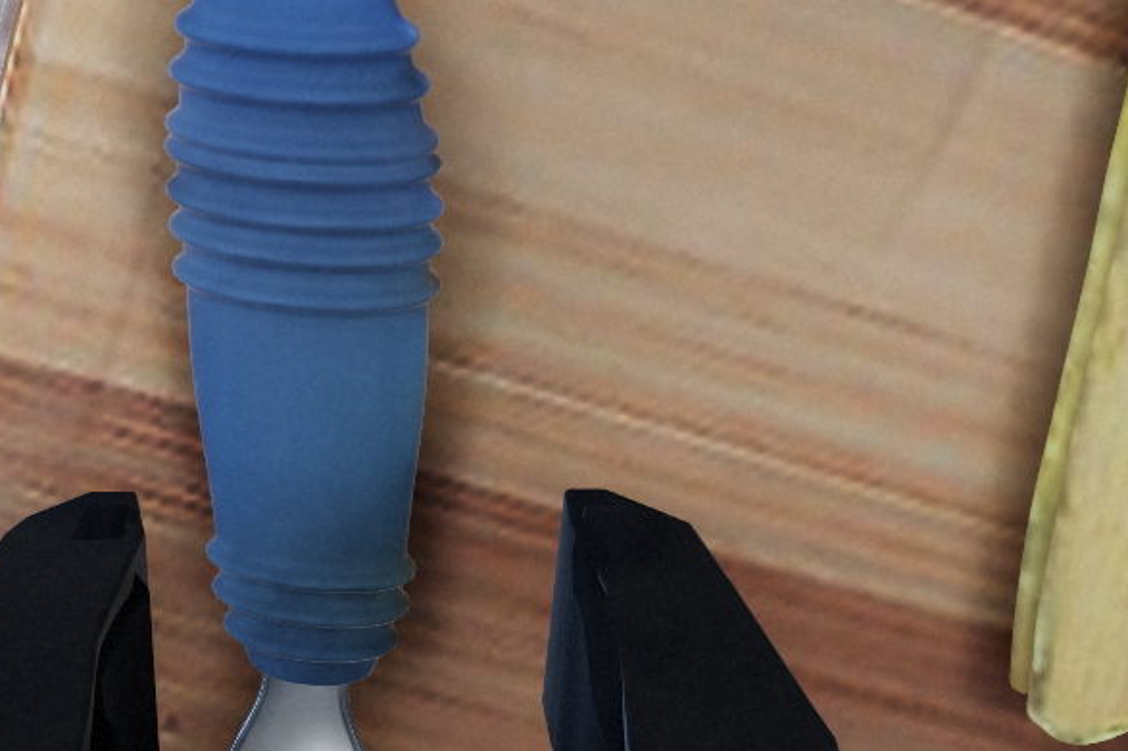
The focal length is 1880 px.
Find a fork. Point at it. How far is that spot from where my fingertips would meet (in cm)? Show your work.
Where the fingertips would meet: at (353, 609), depth ≈ 16.9 cm
Fork: at (293, 114), depth ≈ 15.6 cm
Ahead = object depth − fingertip depth = 15.6 − 16.9 = -1.3 cm
Right of the fingertips ≈ -0.5 cm
Down from the fingertips ≈ -4.2 cm
Distance = √(ahead² + right² + down²) = √((-1.3)² + (-0.5)² + (-4.2)²) = 4.4 cm
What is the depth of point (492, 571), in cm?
20.1
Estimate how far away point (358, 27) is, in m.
0.15
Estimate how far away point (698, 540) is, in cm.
15.6
